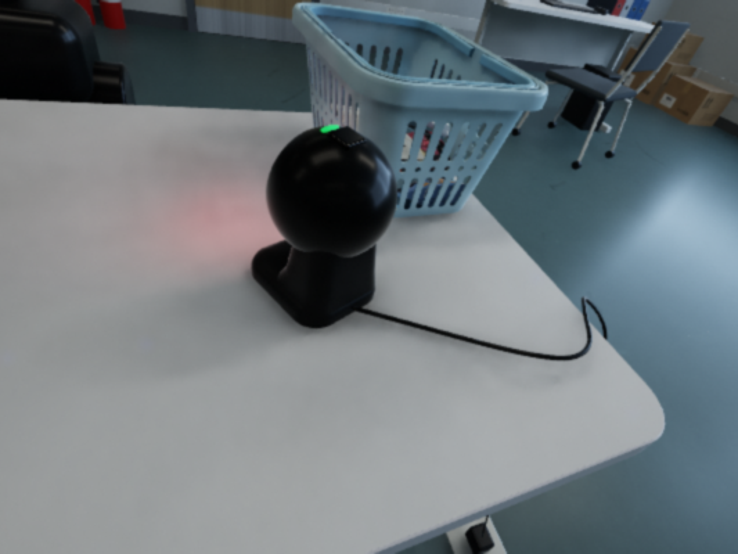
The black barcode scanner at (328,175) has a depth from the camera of 267 millimeters.
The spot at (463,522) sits 262 millimeters from the camera.
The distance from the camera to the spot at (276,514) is 236 millimeters.
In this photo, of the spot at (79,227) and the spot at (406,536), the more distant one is the spot at (79,227).
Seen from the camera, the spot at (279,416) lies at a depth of 279 millimeters.
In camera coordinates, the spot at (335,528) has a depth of 235 millimeters.
